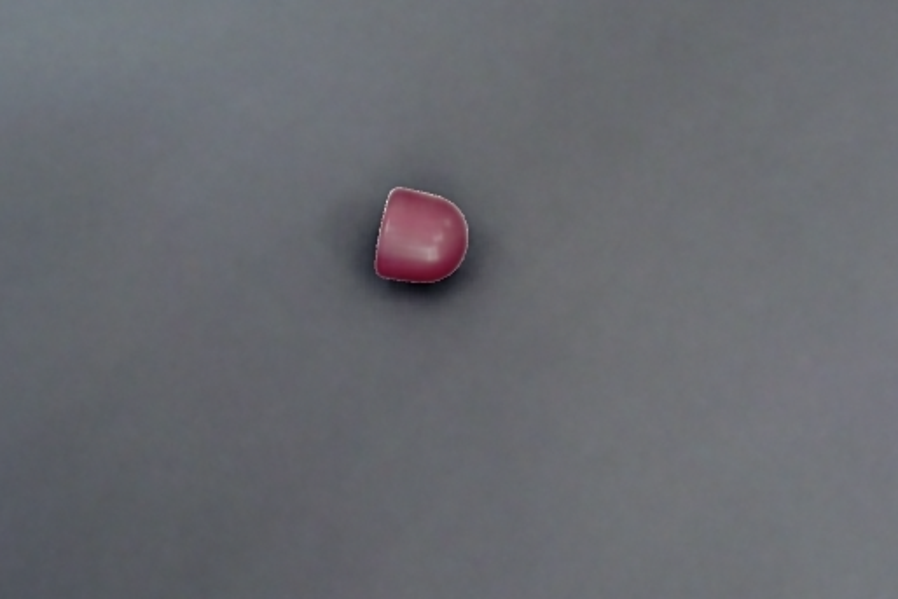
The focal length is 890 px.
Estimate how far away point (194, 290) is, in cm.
12.5
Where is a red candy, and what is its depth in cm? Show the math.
Location: (425, 243)
Endpoints: (414, 282), (432, 194)
Size in pixels = √((432 - 414)² + (282 - 194)²) = 90 px
Real size ≈ 1.2 cm
Distance from the camera = focal length · real size / size in pixels = 890 · 1.2 / 90 = 11.9 cm
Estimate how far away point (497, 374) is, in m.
0.119
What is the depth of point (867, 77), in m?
0.159
